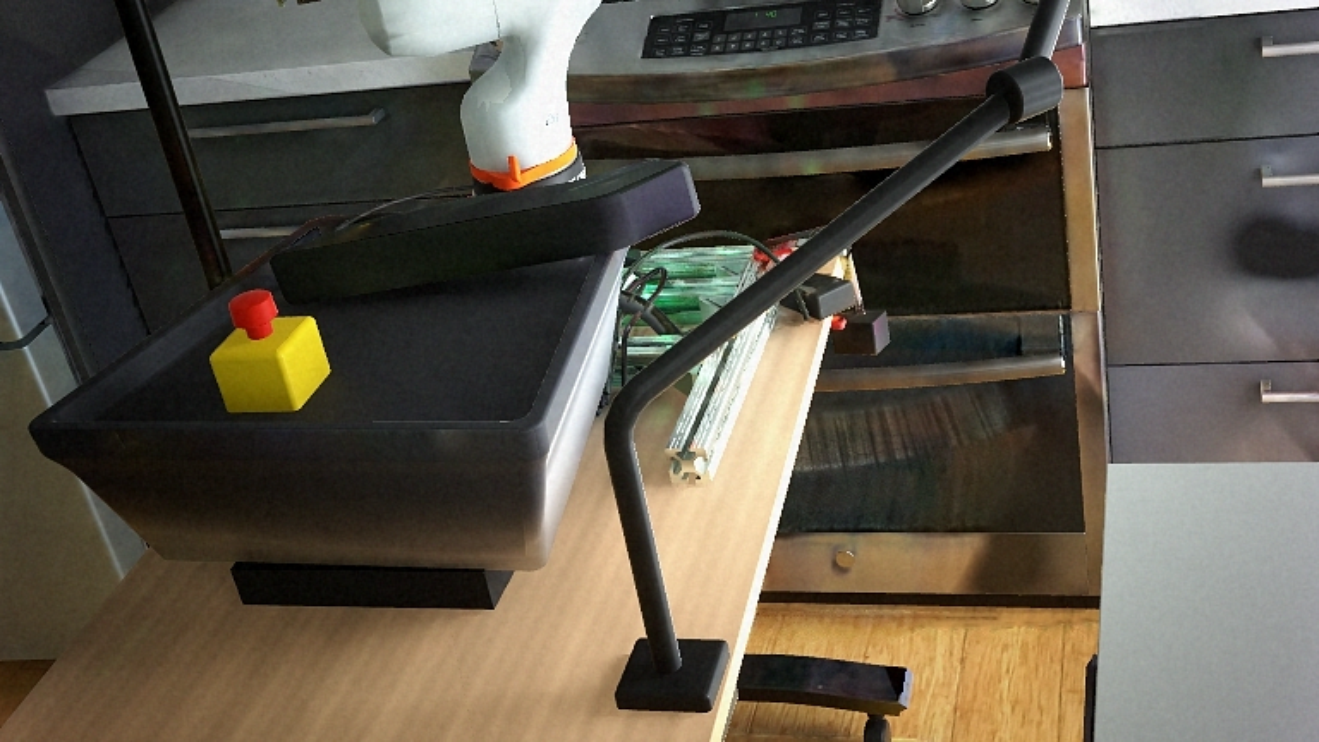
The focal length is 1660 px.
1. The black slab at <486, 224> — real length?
Approximately 0.41 metres.
